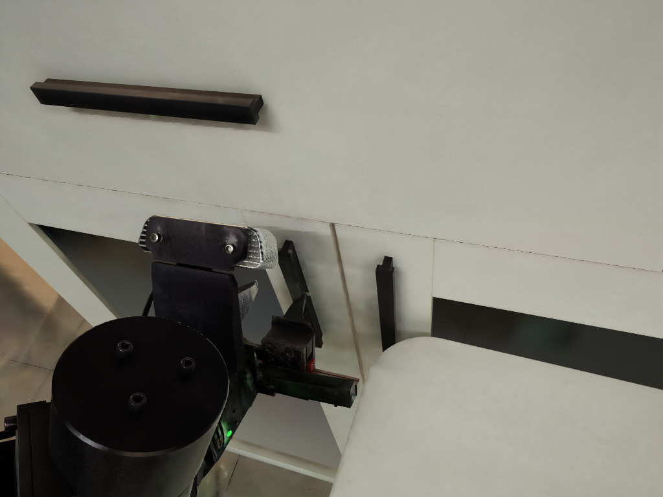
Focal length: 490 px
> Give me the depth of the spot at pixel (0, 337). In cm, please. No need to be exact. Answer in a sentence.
It's 144cm away.
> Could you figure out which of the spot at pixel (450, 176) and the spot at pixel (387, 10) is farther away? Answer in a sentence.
I'd go with the spot at pixel (450, 176).
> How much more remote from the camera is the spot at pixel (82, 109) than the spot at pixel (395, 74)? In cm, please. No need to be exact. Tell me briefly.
9cm behind.
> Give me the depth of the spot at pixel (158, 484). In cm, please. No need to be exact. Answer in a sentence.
Its depth is about 17cm.
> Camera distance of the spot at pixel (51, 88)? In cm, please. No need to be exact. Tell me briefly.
Depth: 29cm.
